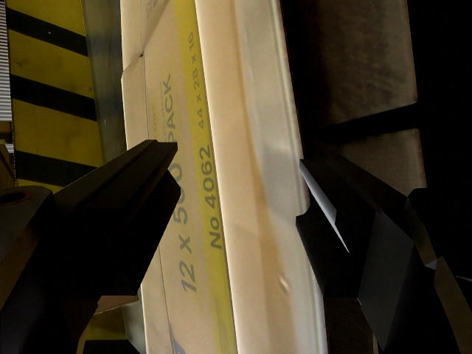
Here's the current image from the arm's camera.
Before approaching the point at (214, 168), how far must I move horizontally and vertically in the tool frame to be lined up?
Left 0.6 in, then down 1.5 in

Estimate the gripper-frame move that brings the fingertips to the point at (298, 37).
Right 1.4 in, then up 2.1 in, then forward 2.6 in

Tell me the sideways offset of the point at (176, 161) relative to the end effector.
Left 2.4 in

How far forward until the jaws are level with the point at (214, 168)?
4.4 in

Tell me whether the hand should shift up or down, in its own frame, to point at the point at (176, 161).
Down

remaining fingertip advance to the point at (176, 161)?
6.7 in

